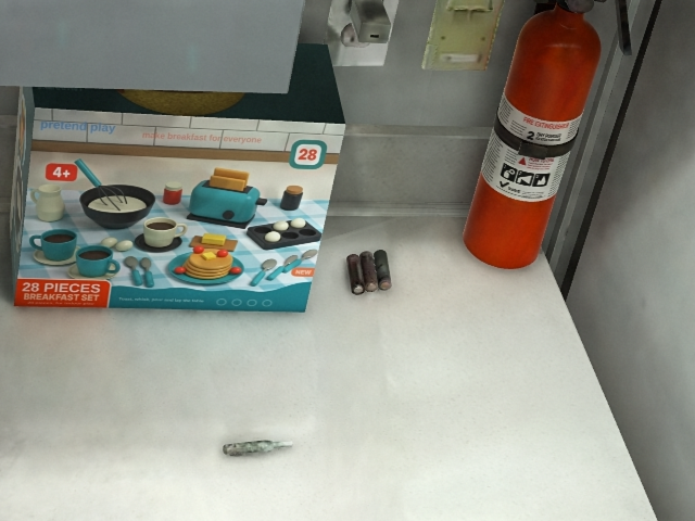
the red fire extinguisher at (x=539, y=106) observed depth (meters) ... 1.85
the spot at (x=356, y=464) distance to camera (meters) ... 1.73
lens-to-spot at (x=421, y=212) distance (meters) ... 2.03
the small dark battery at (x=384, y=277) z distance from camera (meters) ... 1.92
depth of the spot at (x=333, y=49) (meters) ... 1.88
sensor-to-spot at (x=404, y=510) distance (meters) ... 1.69
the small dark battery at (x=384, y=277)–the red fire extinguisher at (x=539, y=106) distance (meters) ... 0.23
